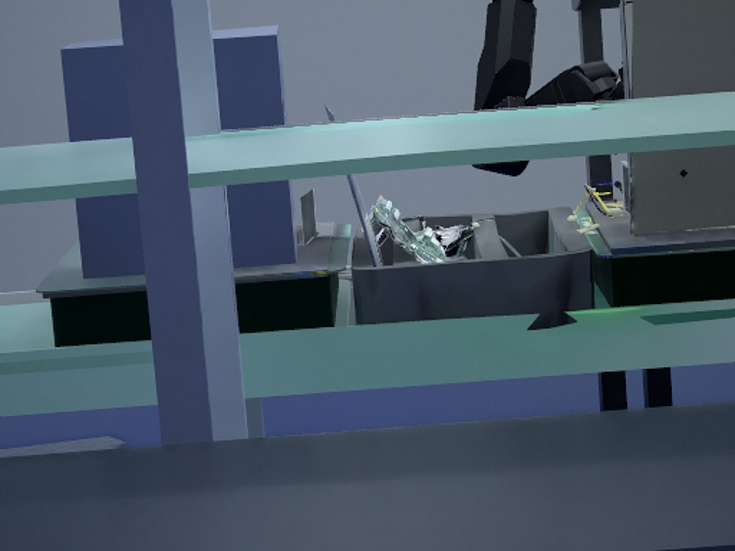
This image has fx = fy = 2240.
The surface at 699,25 — depth? A rough figure will do. Tell me briefly. -> About 360 centimetres from the camera.
Does the surface at 729,230 appear deeper in the image than the surface at 583,16? Reply YES or NO. -> NO
What depth would a depth sensor at the camera report for the long thin blue-grey bar at 353,190? A rough figure will do. Tell me briefly. -> Approximately 365 centimetres.
From the camera's viewpoint, is the surface at 702,59 closer in than the surface at 501,16? Reply YES or NO. -> YES
